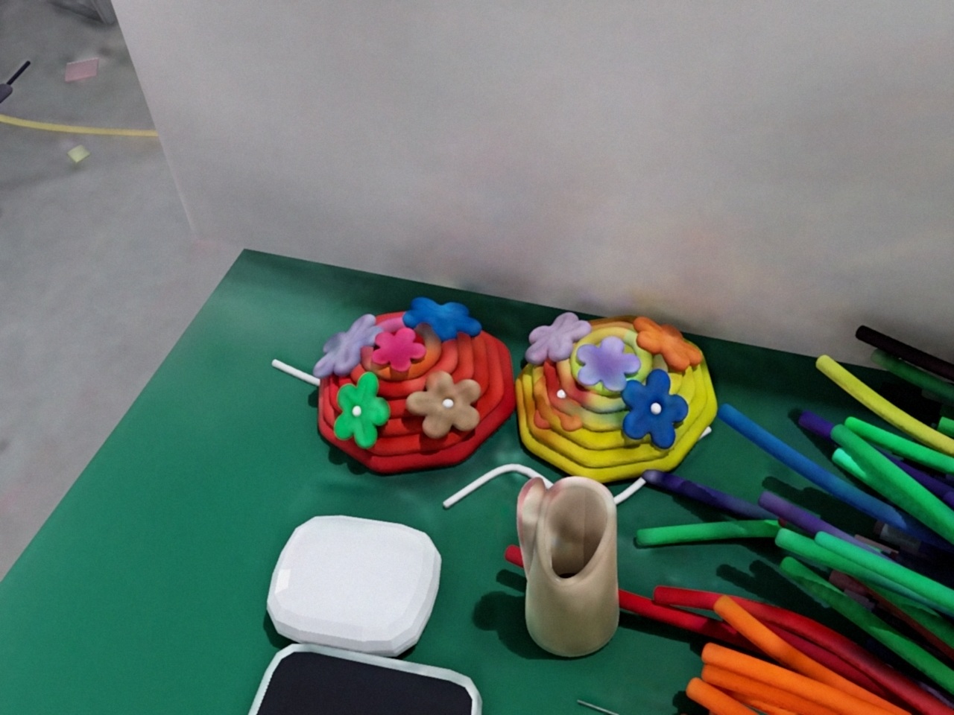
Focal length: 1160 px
the red flowered dome at (434, 365) how wide
A rough figure will do. 8 centimetres
Who is nearer to the camera, the beige hollow cylinder at (555, 547) or the red flowered dome at (434, 365)? the beige hollow cylinder
Could you tell me the width of the beige hollow cylinder at (555, 547)? A rough figure will do. 3 centimetres
I need the width of the yellow flowered dome at (629, 391). A rough figure will do. 8 centimetres
